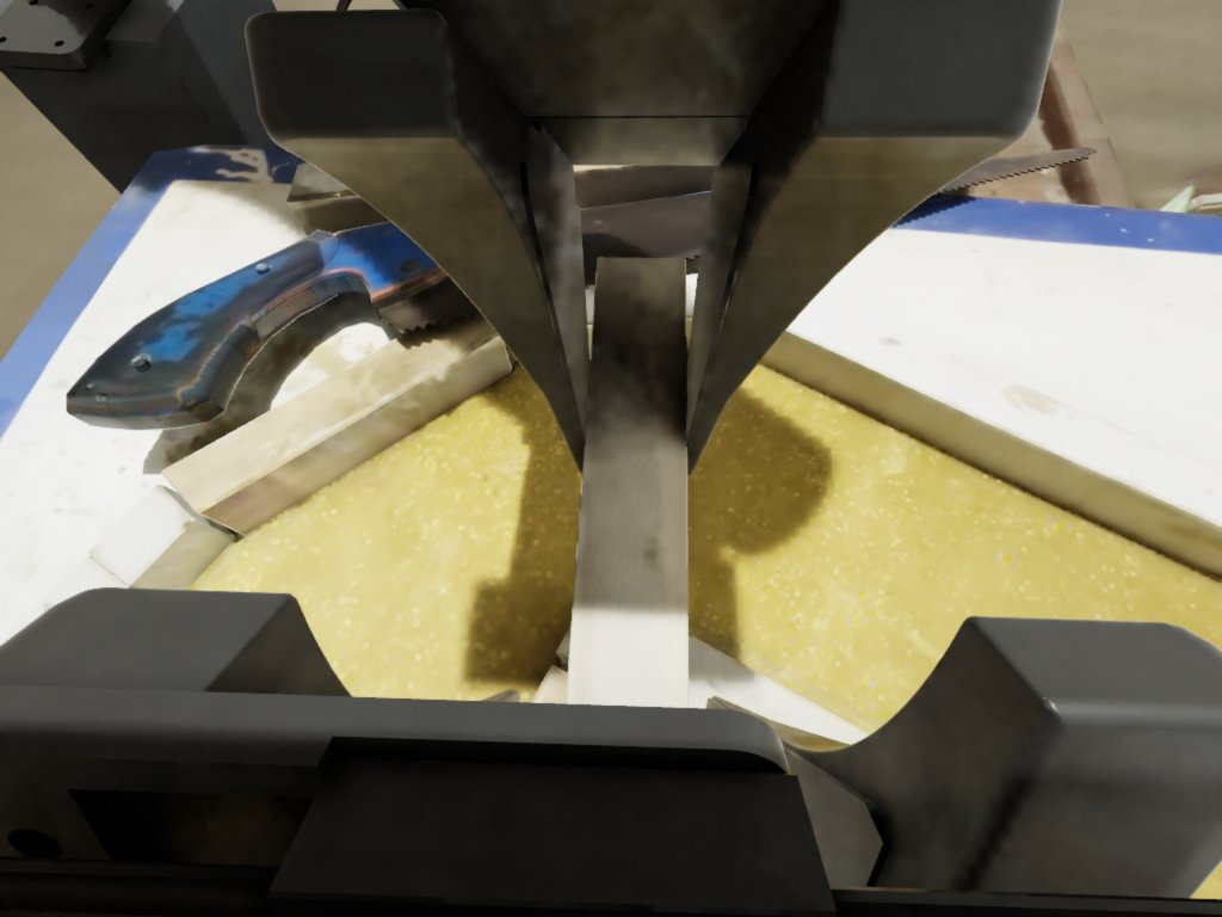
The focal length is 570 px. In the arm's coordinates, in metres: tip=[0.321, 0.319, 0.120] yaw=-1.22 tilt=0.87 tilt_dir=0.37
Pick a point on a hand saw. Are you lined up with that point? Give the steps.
Hand saw: pixel (197, 376)
Going straight down, the gripper lands at: (614, 706)
Gap right in the picture ~ -0.160 m
Gap up in the picture ~ 0.110 m
Picture right, in the arm's axes = (cos(yaw), sin(yaw)) = (cos(-1.22), sin(-1.22)) = (0.344, -0.939)
Picture up, in the arm's axes = (-sin(yaw), cos(yaw)) = (0.939, 0.344)
Move = gap right * picture right + gap up * picture up = -0.160 * (0.344, -0.939) + 0.110 * (0.939, 0.344) = (0.048, 0.188) m
New position = tip + move = (0.321, 0.319) + (0.048, 0.188) = (0.369, 0.507) m
Length of the move = sqrt(0.048**2 + 0.188**2) = 0.194 m
Lined up (within 0.02 m)? 0.194 >= 0.02, so no
